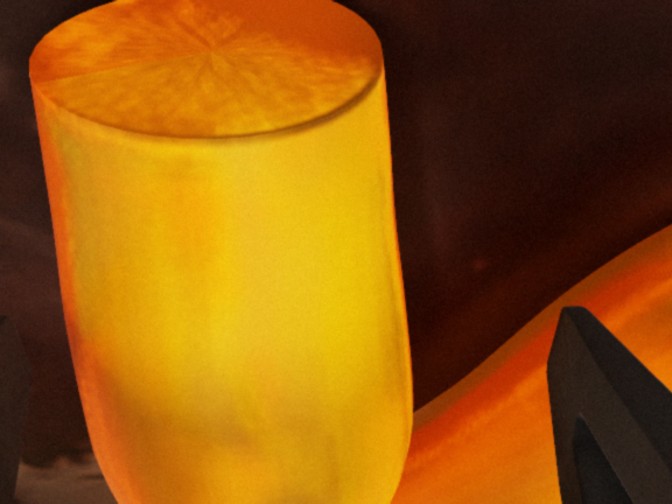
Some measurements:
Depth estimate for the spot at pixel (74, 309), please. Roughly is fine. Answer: approx. 12 cm
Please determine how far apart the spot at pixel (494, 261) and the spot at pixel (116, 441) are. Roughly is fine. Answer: approx. 8 cm
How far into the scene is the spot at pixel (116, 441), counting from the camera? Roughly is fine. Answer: approx. 13 cm
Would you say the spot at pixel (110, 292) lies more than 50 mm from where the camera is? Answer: yep
